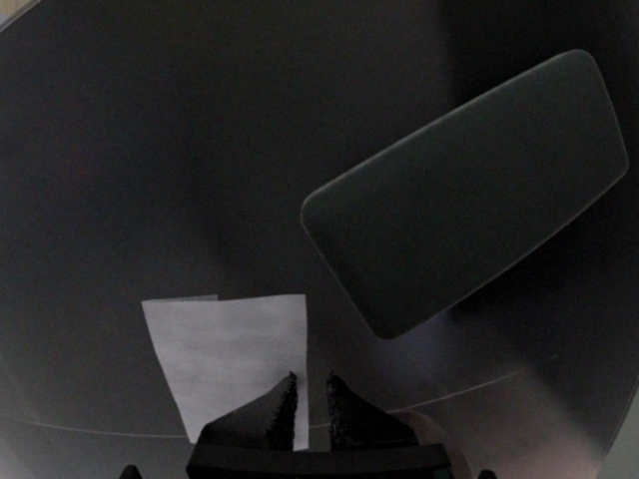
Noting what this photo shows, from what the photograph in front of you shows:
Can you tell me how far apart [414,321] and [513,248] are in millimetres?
49

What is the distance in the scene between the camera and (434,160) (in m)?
0.104

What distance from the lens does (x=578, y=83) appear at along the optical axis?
0.096m

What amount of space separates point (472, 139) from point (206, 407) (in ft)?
0.591

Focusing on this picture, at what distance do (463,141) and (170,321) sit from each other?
0.144m

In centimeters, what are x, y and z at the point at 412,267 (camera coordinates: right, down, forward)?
(3.3, 1.0, 11.3)

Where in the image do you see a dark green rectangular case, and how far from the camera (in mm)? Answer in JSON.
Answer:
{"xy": [403, 249], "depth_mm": 112}

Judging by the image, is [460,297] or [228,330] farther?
[228,330]

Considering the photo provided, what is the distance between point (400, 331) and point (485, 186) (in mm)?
63

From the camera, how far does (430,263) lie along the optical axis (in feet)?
0.371

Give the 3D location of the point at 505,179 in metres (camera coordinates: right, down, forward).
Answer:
(0.069, -0.022, 0.106)

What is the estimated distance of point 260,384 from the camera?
0.153 meters

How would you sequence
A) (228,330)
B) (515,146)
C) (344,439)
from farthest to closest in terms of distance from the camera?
(228,330)
(515,146)
(344,439)

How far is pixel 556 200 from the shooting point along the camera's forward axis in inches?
4.27

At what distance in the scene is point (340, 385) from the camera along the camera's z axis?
131 mm

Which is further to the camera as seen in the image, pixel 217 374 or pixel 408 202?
pixel 217 374

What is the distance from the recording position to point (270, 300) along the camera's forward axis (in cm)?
14.0

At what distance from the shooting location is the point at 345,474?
6.6 cm
